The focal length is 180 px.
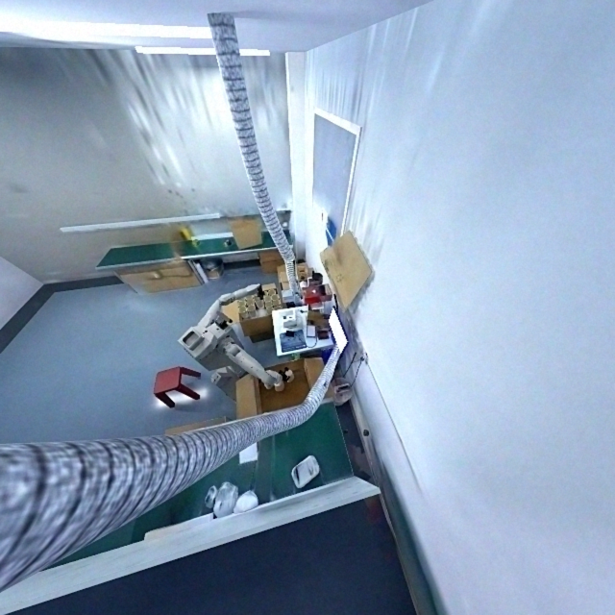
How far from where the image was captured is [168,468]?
1.017 ft

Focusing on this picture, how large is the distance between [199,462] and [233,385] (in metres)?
1.957

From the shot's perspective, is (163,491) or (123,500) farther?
(163,491)

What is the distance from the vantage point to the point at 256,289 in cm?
225.7

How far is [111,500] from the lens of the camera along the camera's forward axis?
0.713 ft

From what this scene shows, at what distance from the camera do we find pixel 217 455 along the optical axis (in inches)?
19.21

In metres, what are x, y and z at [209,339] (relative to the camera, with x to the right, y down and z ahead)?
(-0.805, 0.266, 1.510)

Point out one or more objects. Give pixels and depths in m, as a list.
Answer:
- monitor (337, 325): 1.838 m
- red stool (162, 382): 2.158 m
- silver duct hose (267, 207): 1.374 m
- blue printed sheet (292, 346): 2.112 m

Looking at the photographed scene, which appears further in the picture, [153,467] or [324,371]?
[324,371]

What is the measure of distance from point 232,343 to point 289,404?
0.998 meters

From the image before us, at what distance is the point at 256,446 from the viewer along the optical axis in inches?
60.66

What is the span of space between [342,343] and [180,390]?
2.020 meters

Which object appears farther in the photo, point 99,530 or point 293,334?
point 293,334

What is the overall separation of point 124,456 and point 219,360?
165.5 cm

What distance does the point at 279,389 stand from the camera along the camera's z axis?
213.5cm

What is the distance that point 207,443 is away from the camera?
1.478 feet

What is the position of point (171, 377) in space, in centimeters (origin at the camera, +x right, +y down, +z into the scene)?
(-163.5, 83.8, 220.0)

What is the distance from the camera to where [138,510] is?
10.44 inches
